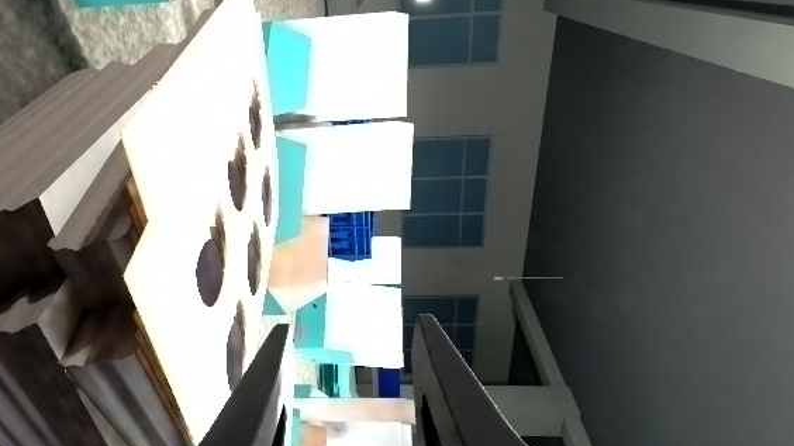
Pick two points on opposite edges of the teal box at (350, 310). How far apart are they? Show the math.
Real size ~ 21.4 cm
Opposite edges: (347, 364), (353, 266)
Size in pixels = sqrt((353 - 347)**2 + (364 - 266)**2) = 98 px
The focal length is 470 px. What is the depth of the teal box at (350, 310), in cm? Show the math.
Distance = focal length * real size / size in pixels = 470 * 21.4 / 98 = 102.6 cm
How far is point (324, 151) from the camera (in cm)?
54.1
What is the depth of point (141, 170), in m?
0.115
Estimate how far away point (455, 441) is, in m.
0.063
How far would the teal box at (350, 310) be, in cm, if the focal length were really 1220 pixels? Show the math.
Distance = focal length * real size / size in pixels = 1220 * 21.4 / 98 = 266.4 cm
